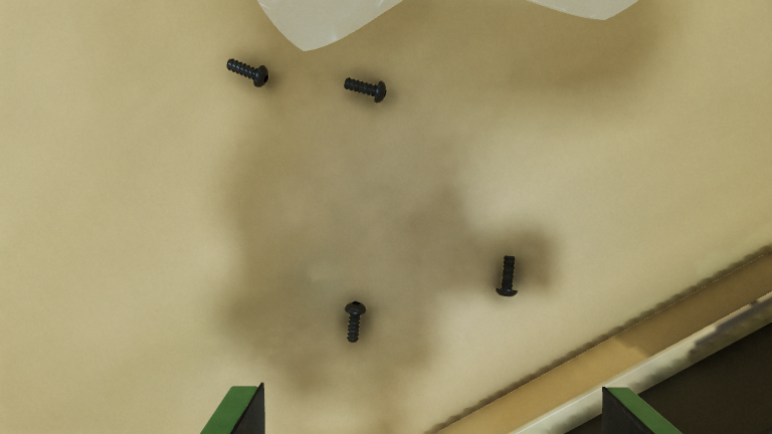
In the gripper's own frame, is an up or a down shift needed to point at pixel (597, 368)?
down

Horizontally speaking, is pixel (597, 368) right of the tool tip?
yes

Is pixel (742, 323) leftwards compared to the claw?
no

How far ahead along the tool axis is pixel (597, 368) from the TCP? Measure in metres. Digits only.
0.101

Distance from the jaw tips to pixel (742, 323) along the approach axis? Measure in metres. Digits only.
0.086

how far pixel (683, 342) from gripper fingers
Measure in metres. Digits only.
0.145

